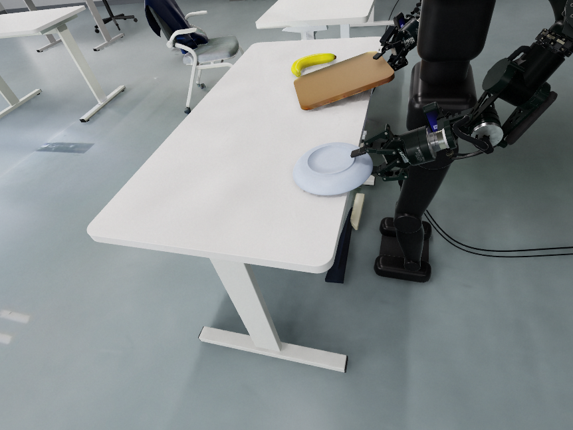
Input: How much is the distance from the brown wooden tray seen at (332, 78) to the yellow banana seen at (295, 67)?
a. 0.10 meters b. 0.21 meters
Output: b
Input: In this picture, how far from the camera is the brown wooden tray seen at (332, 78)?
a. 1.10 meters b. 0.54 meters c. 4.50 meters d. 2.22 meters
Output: a
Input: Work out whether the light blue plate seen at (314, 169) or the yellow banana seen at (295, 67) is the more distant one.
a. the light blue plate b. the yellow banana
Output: b
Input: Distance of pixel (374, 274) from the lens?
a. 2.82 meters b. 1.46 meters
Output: b
